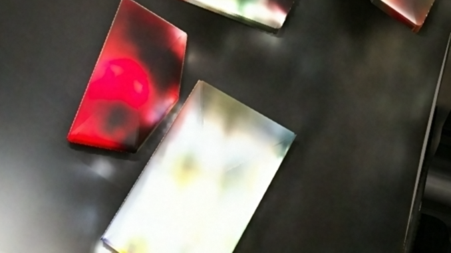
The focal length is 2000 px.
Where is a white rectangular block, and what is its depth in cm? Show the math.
Location: (190, 204)
Opposite edges: (150, 158), (250, 219)
Apparent size = √((250 - 150)² + (219 - 158)²) = 117 px
True size ≈ 3.7 cm
Distance = focal length · true size / apparent size = 2000 · 3.7 / 117 = 63.2 cm
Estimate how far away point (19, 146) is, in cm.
62.2
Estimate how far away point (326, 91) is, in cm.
66.4
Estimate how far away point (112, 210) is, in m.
0.615
